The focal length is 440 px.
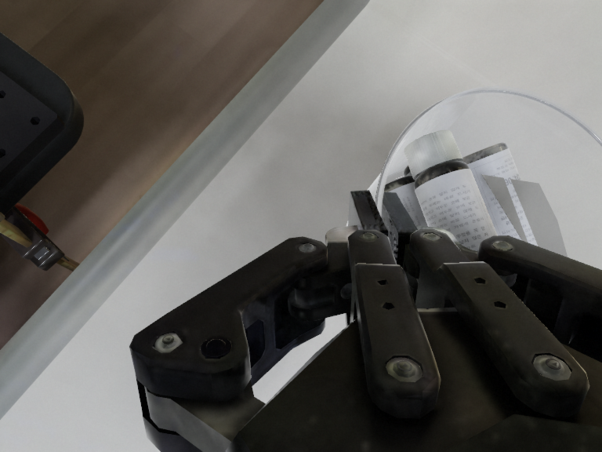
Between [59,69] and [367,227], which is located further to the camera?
[59,69]

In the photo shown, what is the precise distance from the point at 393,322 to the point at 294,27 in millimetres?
1245

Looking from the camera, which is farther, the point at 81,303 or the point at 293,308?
the point at 81,303

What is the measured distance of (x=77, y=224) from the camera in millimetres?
1014

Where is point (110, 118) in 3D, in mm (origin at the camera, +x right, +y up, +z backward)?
(-463, 263, -1082)

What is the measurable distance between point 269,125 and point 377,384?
29.2 centimetres

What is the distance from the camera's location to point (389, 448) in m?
0.07

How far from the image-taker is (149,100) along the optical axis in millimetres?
1104

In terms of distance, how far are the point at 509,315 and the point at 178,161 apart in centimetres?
29.3

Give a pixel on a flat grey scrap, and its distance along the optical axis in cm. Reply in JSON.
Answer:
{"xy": [551, 231], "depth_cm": 19.8}

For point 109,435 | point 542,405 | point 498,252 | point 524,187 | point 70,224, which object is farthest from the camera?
point 70,224

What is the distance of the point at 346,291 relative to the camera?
13.0 cm

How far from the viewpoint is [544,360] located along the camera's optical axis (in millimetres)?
76

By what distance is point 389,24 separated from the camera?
378mm

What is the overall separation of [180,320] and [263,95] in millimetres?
287

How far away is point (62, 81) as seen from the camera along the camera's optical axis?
321mm

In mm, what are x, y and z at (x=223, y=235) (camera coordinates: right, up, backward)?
(-55, -7, -319)

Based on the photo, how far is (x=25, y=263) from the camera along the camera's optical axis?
98.1 cm
